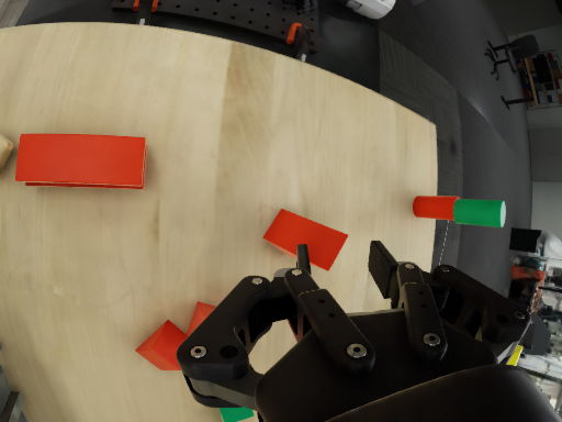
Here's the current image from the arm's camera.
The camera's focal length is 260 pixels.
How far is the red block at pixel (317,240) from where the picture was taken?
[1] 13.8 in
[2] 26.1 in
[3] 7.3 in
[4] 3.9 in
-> 3
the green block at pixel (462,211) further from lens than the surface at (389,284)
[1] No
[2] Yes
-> 2
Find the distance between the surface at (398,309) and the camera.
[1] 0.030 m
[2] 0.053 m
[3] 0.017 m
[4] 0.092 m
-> 4
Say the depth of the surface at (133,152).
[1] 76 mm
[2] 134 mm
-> 2
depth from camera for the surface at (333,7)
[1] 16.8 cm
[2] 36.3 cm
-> 2
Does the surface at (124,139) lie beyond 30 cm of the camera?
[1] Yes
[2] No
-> 2
